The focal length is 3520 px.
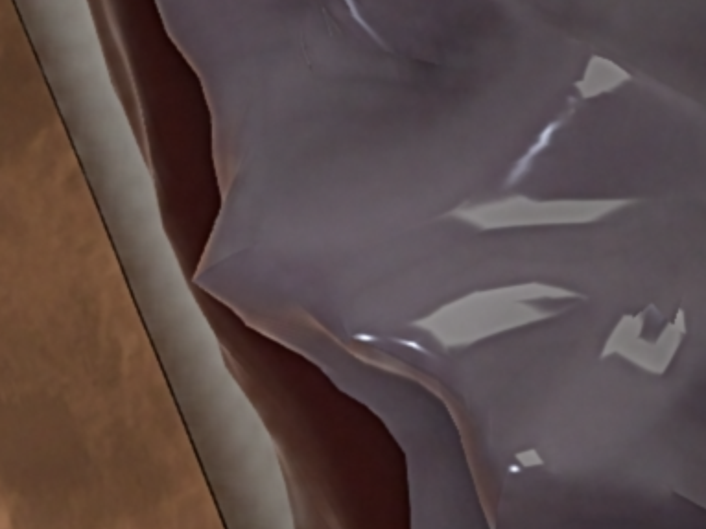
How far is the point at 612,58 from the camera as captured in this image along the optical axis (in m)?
0.45

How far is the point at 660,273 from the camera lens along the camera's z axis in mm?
452

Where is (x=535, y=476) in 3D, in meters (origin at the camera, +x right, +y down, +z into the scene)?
(0.023, 0.027, 0.445)

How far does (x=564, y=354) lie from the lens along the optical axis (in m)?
0.45

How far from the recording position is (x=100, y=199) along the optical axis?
25.90 inches

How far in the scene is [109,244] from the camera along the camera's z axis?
0.60m

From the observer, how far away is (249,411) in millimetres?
648

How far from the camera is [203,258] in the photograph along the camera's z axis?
0.48 metres

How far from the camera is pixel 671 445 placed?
1.487 feet

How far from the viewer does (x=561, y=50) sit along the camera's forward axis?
0.45 meters
